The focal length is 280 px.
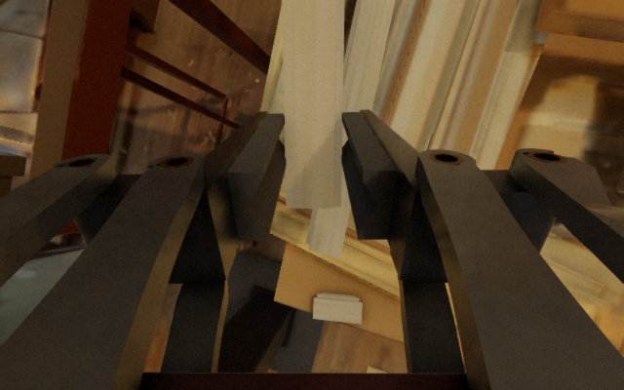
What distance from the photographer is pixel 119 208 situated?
1.49 inches

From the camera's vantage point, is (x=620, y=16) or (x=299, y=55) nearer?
(x=299, y=55)

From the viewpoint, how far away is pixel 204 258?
0.189 feet

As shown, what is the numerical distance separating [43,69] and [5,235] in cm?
21.5

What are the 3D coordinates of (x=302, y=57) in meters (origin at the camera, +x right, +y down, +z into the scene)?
(-0.004, -0.054, 0.108)

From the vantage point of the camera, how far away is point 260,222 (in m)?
0.070

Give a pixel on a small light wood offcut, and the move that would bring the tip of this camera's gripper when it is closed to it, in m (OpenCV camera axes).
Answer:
[344,306], offset (0.031, 0.135, 0.154)

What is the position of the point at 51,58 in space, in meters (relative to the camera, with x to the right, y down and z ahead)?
(-0.168, -0.088, 0.179)

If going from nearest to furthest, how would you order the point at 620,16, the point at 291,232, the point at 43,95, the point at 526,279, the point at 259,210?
the point at 526,279 → the point at 259,210 → the point at 620,16 → the point at 43,95 → the point at 291,232

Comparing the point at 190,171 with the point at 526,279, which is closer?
the point at 526,279

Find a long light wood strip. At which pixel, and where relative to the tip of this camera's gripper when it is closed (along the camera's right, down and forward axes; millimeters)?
(301, 58), offset (-5, -28, -11)

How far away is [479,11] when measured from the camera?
0.190 metres

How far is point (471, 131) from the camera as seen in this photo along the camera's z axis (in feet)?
0.616

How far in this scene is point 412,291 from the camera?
5.9 cm

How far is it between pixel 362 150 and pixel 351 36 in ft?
0.460

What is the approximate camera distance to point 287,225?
0.266 metres

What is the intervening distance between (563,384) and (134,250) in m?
0.038

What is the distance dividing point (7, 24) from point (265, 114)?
206 mm

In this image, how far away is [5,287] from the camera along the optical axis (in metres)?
0.741
